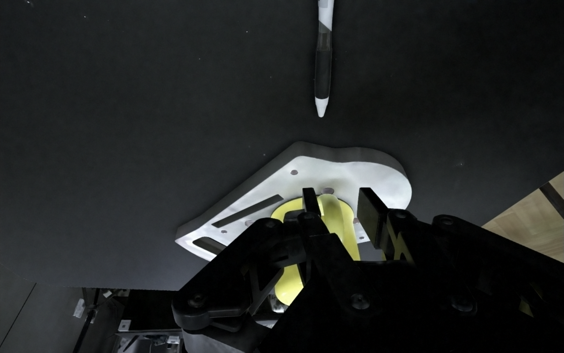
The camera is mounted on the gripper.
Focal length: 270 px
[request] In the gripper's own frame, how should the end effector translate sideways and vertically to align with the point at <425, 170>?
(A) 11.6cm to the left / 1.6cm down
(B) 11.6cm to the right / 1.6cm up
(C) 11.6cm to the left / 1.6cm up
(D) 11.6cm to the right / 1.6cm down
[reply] (D)
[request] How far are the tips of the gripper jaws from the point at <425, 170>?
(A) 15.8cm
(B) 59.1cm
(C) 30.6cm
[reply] (A)
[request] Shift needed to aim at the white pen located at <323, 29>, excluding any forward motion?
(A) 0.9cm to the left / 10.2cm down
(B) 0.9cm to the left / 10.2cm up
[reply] (B)
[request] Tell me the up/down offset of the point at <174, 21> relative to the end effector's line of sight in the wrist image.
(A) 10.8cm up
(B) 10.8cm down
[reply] (A)
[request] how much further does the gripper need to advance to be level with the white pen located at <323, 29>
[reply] 2.6cm.
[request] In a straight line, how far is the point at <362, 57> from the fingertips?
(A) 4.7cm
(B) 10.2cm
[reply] (B)
